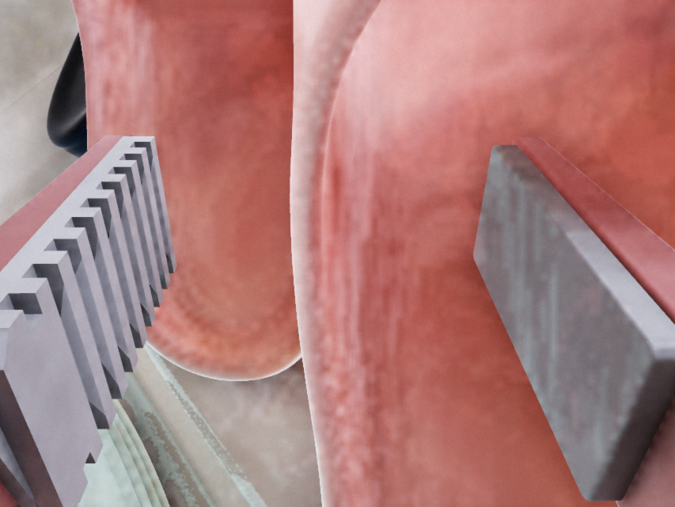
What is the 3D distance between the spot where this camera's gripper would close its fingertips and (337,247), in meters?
0.034

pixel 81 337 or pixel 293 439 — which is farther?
pixel 293 439

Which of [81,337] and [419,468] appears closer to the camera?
[81,337]

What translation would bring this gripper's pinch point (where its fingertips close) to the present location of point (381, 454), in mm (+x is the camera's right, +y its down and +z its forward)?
(11, 50, 38)

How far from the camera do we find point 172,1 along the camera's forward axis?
17.3 centimetres

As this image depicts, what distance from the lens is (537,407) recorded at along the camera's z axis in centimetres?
10.5

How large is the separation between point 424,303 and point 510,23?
6.4cm

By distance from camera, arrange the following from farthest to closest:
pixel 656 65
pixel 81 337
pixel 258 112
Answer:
pixel 258 112, pixel 656 65, pixel 81 337

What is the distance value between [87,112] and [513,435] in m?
0.138

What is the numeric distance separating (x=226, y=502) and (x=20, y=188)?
0.189 meters

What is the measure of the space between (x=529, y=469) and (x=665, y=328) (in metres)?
0.079

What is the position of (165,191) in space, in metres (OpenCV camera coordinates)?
(-0.053, -0.019, 0.162)

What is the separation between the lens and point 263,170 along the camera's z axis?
164mm

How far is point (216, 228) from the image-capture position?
0.161 m

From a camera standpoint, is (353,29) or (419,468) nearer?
(353,29)

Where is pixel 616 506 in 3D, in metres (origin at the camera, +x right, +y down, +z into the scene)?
(0.053, 0.048, 0.101)

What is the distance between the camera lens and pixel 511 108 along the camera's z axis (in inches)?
4.39

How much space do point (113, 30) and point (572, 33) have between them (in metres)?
0.127

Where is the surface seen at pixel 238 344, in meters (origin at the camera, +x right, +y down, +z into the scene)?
(-0.028, 0.026, 0.151)

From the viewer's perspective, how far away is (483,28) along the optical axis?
0.117 meters

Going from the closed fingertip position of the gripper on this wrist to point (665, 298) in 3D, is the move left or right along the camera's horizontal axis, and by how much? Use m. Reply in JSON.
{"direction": "right", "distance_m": 0.027}

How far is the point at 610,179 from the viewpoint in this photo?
103mm

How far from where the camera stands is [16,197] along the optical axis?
0.262 meters

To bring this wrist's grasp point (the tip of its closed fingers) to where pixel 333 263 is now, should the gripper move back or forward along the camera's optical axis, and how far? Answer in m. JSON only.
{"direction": "forward", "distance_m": 0.032}

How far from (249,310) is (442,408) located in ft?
0.227

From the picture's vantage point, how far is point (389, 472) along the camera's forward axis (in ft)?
0.373

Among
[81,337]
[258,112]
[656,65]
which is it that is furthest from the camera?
[258,112]
